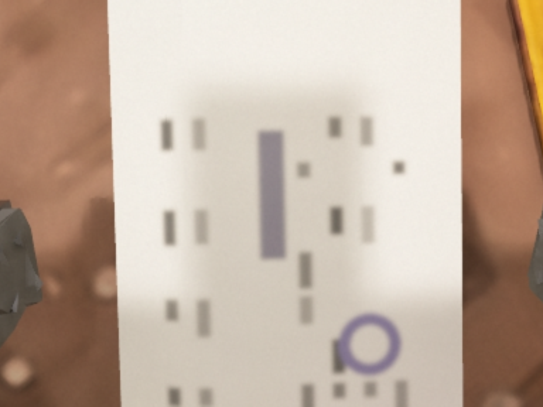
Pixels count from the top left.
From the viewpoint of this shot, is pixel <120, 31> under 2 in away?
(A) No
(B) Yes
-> A
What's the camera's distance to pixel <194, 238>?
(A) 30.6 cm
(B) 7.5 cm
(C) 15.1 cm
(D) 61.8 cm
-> B
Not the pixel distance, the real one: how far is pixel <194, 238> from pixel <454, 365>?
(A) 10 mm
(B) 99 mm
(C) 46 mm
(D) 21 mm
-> C
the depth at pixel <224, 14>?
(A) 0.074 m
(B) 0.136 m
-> A
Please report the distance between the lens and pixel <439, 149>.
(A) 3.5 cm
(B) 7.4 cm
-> B
